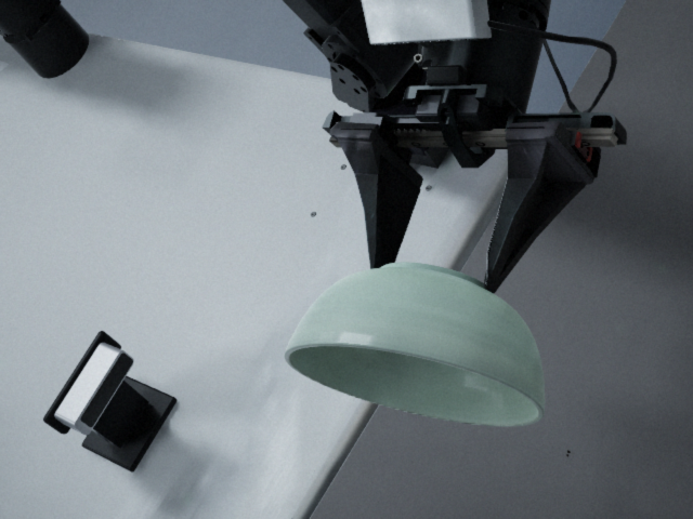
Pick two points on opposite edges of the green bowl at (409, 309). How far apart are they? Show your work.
Physical span ≈ 11.8 cm
Edge pixels: (307, 310), (542, 369)
Span in pixels = √((542 - 307)² + (369 - 310)²) = 242 px
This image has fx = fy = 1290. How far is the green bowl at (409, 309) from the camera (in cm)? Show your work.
Distance from the camera = focal length × physical span / span in pixels = 1290 × 11.8 / 242 = 62.9 cm
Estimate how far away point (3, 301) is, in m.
1.173
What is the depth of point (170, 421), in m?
1.000
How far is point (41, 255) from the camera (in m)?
1.185
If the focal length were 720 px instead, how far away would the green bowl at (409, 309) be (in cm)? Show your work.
Distance from the camera = focal length × physical span / span in pixels = 720 × 11.8 / 242 = 35.1 cm
